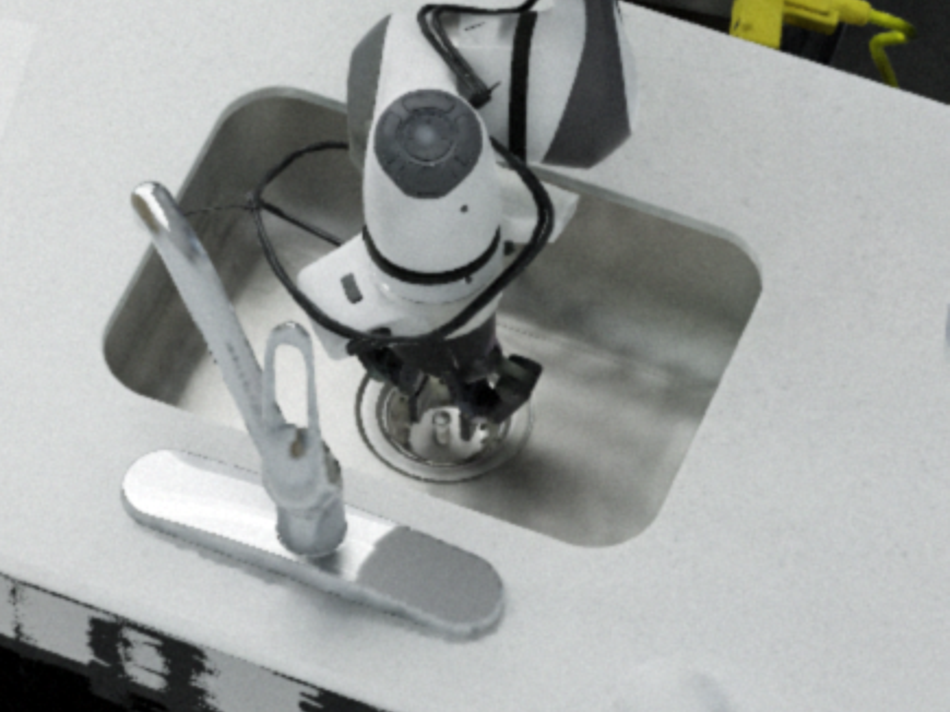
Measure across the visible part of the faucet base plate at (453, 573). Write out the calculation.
Real span ≈ 25.7 cm
Opposite edges: (124, 471), (503, 607)
Apparent span = √((503 − 124)² + (607 − 471)²) = 403 px
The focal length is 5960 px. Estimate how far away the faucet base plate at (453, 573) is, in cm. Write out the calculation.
Distance from the camera = focal length × real span ÷ apparent span = 5960 × 25.7 ÷ 403 = 380.1 cm
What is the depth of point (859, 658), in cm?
367.5
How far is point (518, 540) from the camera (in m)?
3.734
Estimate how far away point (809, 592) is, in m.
3.704
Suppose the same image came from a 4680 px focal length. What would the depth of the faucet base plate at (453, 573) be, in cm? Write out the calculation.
Distance from the camera = focal length × real span ÷ apparent span = 4680 × 25.7 ÷ 403 = 298.5 cm
